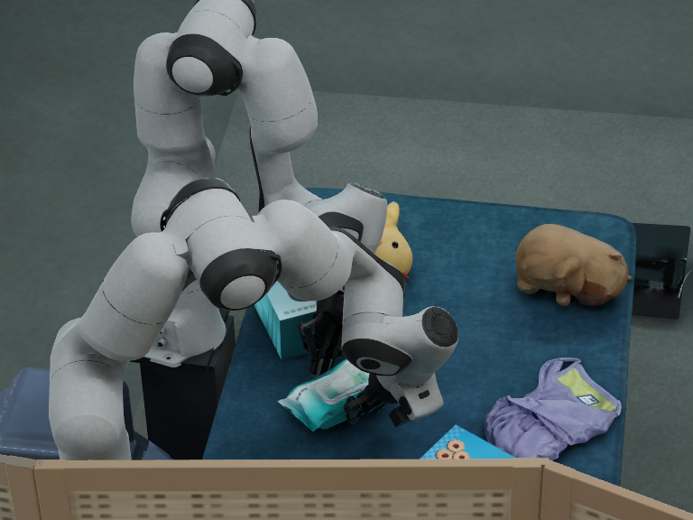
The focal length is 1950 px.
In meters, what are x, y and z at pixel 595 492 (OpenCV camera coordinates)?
(0.245, 0.229, 1.921)

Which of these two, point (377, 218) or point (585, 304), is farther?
point (585, 304)

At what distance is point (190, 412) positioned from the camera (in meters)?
3.575

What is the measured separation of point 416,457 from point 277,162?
55.1cm

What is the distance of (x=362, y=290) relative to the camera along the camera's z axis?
10.226 feet

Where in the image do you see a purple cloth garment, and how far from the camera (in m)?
(570, 411), 3.344 m

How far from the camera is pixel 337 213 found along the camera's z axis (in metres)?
3.271

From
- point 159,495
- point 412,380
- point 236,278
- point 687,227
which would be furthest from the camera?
point 687,227

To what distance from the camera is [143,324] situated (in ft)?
9.244

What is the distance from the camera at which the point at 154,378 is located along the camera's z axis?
3.538 meters

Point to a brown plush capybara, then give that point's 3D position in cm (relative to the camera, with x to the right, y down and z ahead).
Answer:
[595, 264], at (45.4, 0.7, 354.5)

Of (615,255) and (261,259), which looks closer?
(261,259)

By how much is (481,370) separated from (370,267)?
1.519ft

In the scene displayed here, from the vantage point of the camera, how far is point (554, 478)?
193.7 centimetres

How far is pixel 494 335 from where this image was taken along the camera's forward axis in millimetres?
3541

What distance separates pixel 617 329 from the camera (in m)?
3.548

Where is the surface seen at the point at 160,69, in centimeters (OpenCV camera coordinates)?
(-29.8, -30.4, 312.1)

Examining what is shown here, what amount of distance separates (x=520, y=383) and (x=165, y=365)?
0.631 meters

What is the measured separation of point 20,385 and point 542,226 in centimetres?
99.5
